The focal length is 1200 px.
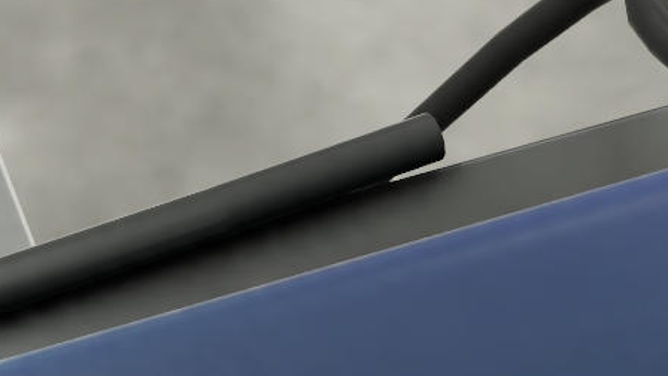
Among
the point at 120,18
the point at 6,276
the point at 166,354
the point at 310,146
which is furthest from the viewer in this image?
the point at 120,18

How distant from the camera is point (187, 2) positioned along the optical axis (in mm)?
1267

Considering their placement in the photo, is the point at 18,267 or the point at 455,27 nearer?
the point at 18,267

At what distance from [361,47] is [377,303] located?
3.678 ft

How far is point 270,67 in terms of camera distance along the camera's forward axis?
1.225 metres

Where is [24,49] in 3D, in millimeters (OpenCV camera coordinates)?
(-318, -142, 1228)

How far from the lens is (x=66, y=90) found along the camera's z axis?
1204 millimetres

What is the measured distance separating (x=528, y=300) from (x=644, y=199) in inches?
0.80

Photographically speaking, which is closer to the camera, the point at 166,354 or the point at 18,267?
the point at 166,354

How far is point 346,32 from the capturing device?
1.253 meters

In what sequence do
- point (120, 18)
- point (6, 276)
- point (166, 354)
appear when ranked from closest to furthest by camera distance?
point (166, 354)
point (6, 276)
point (120, 18)

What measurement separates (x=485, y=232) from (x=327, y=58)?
1.102 m

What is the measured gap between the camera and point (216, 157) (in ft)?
3.829

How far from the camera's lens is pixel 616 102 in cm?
121.5

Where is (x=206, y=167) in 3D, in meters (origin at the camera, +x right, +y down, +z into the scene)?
(-0.124, -0.020, 1.160)

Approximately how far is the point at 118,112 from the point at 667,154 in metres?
0.948

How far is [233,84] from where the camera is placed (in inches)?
47.77

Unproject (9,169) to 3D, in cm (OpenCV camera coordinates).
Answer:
(-31.3, -1.8, 115.3)

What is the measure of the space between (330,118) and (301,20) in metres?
0.129

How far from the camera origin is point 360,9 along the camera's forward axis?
1269 millimetres

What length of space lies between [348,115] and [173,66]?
0.187 m

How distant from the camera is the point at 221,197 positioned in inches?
10.57

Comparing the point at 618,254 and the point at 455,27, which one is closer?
the point at 618,254
